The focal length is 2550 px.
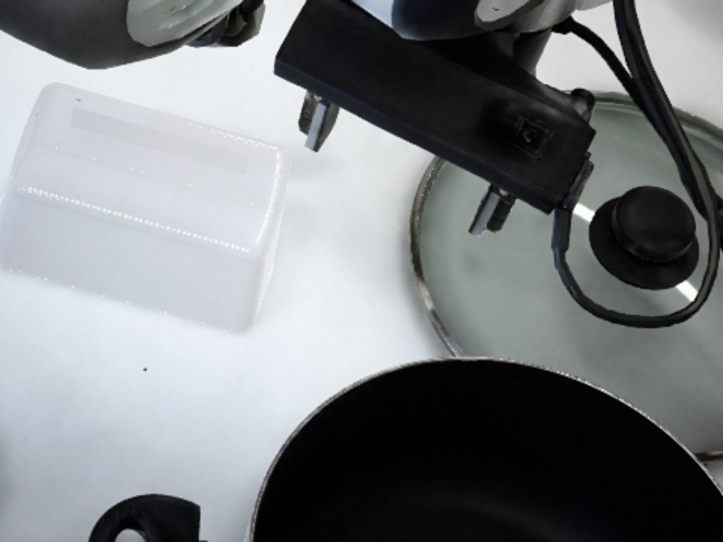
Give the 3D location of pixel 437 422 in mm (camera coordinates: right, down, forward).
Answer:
(37, 75, 1257)

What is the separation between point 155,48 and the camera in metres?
0.592

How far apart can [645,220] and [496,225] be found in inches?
6.30

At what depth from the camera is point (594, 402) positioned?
1230 millimetres

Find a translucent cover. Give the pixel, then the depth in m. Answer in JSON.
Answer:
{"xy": [91, 220], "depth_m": 1.278}

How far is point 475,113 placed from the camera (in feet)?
3.445

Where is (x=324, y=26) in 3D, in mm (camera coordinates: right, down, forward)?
(-15, -101, 1057)

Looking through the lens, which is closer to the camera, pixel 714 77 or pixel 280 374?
pixel 280 374

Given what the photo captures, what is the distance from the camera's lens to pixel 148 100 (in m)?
1.403

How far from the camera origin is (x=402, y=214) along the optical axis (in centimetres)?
139.6

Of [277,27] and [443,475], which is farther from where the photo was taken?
[277,27]

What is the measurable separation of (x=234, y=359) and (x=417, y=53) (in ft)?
1.009

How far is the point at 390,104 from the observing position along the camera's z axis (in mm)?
1050

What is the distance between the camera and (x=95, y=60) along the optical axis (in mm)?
582

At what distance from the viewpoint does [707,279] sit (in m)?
1.049

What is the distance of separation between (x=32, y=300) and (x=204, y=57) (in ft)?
0.646

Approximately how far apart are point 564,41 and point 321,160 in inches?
7.19
